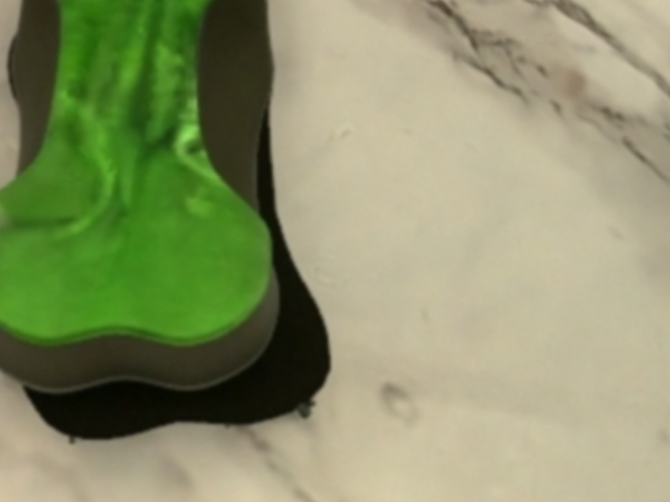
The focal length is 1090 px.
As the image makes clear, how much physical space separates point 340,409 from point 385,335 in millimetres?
13

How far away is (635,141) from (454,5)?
0.04m

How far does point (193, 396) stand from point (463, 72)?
74 millimetres

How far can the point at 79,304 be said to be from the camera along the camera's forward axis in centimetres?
12.4

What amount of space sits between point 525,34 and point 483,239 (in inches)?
1.79

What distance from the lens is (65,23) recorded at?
0.15 m

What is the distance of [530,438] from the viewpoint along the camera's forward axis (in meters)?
0.14

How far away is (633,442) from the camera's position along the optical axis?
14.6 centimetres

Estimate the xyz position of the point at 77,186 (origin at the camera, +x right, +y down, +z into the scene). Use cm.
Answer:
(-3.1, -0.8, 13.3)

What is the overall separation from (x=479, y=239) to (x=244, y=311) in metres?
0.05

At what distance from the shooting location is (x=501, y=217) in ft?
0.54

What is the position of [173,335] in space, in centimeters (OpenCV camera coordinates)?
(-1.8, 0.9, 12.3)

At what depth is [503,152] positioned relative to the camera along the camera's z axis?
17.2 centimetres

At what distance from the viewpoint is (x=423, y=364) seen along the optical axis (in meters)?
0.15

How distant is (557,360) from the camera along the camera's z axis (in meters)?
0.15

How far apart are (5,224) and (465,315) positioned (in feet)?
0.21

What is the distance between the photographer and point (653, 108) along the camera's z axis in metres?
0.18

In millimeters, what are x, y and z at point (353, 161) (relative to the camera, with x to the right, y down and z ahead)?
(3, -14, 167)
